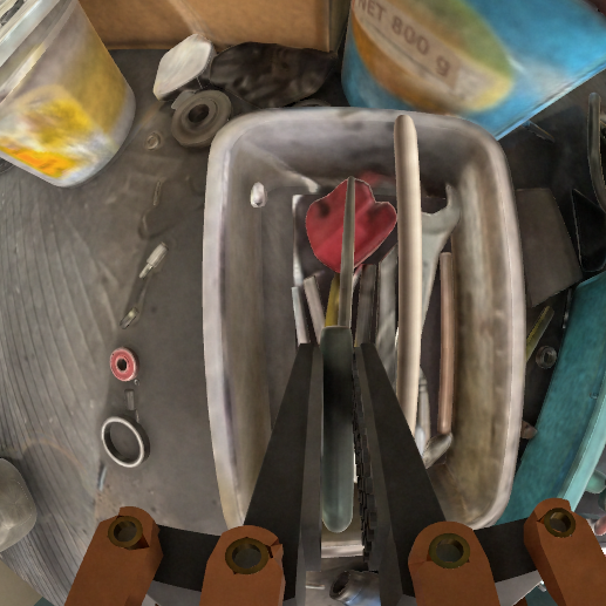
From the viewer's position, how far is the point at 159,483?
0.167 m

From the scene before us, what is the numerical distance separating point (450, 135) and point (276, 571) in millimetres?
141

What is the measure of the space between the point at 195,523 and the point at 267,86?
0.258 meters

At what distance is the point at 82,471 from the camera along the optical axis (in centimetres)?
17.2

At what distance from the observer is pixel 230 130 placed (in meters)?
0.113

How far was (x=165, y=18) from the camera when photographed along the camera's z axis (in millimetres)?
138

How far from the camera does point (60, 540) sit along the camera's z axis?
175mm

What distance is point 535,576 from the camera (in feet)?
0.096

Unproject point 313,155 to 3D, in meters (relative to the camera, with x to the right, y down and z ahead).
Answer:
(0.004, -0.064, 0.133)

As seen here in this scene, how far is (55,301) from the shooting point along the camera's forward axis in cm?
17.4

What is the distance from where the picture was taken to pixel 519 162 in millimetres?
153

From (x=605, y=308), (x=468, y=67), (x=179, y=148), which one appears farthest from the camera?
(x=179, y=148)

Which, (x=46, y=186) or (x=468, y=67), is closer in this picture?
(x=468, y=67)

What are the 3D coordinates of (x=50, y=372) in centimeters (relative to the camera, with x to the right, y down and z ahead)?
(-17.0, 4.5, 17.4)

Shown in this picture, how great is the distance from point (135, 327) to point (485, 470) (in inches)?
7.35

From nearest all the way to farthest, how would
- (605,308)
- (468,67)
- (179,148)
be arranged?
(468,67)
(605,308)
(179,148)

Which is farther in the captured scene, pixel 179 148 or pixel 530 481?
pixel 179 148

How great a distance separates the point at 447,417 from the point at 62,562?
33.8 centimetres

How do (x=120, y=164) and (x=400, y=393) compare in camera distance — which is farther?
(x=120, y=164)

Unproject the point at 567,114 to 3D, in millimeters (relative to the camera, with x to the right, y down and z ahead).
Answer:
(179, -133, 149)

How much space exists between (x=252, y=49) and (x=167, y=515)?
0.283 meters

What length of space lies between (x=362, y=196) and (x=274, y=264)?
5.6cm

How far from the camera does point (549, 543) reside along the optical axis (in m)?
0.029
